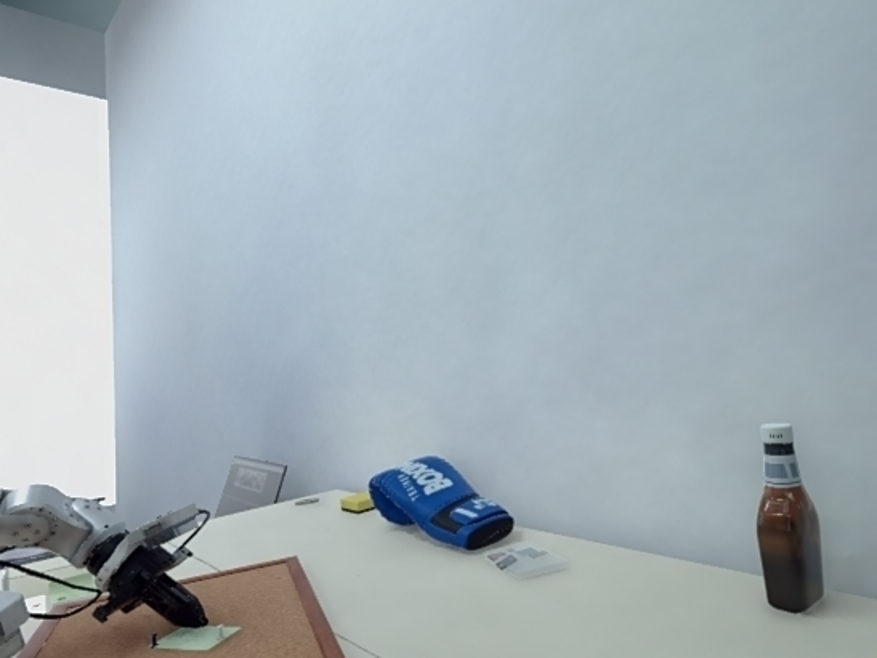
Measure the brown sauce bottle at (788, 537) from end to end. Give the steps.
True size: about 17.2 cm
Endpoints: (781, 444), (794, 614)
Size in pixels = sqrt((794 - 781)^2 + (614 - 444)^2) = 170 px
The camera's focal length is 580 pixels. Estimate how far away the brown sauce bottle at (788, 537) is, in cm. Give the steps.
Depth = focal length * true size / size in pixels = 580 * 17.2 / 170 = 58.7 cm
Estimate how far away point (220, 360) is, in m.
2.02
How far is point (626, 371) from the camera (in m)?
0.87
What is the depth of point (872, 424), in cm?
64.2
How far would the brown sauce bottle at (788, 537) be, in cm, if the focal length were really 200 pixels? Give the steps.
Depth = focal length * true size / size in pixels = 200 * 17.2 / 170 = 20.2 cm
